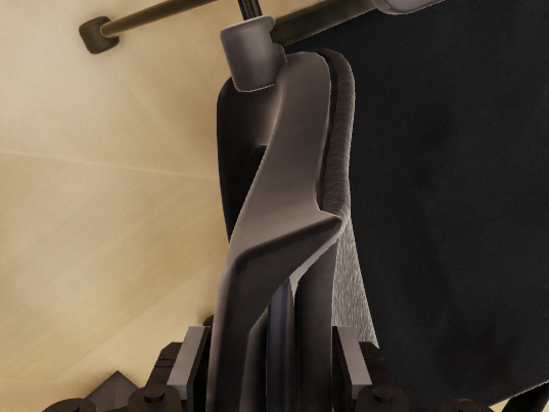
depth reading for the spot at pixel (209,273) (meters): 1.01
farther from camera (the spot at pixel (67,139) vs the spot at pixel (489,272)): spot at pixel (67,139)
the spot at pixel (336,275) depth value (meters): 0.27
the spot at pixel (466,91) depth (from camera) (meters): 0.49
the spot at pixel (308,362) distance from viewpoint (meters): 0.15
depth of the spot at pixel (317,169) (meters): 0.21
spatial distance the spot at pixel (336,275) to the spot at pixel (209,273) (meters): 0.76
